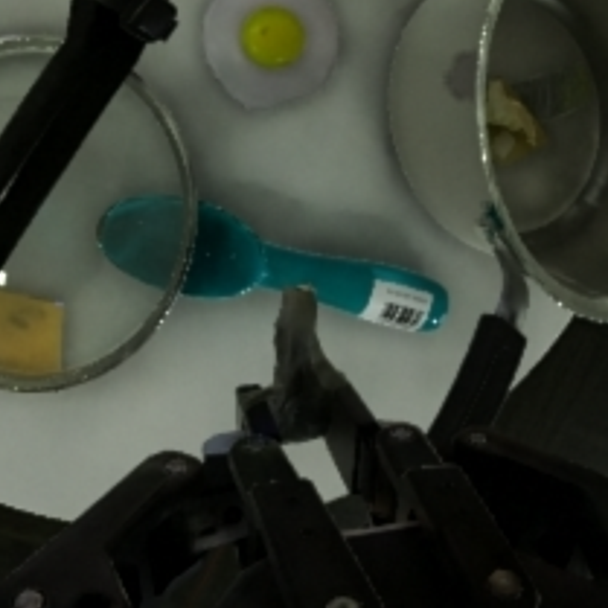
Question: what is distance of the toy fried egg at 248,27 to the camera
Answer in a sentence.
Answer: In camera coordinates, the toy fried egg at 248,27 has a depth of 22.8 centimetres.

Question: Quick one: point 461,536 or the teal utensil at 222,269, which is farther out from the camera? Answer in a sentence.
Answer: Of the teal utensil at 222,269 and point 461,536, the one with the larger depth is the teal utensil at 222,269.

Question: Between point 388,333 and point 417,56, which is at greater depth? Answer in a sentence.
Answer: Given point 388,333 and point 417,56, the farther one from the lens is point 388,333.

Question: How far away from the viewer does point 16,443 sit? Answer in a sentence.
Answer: Point 16,443 sits 26.9 centimetres from the camera.

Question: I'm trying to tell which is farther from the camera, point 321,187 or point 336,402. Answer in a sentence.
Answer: As for point 321,187 and point 336,402, the farther away is point 321,187.

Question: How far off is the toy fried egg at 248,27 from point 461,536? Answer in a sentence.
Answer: Point 461,536 and the toy fried egg at 248,27 are 22.7 centimetres apart.

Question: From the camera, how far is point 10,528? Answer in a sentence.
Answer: The picture puts point 10,528 at a depth of 106.3 centimetres.

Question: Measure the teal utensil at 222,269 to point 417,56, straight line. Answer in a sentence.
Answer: The distance of the teal utensil at 222,269 from point 417,56 is about 13.7 centimetres.

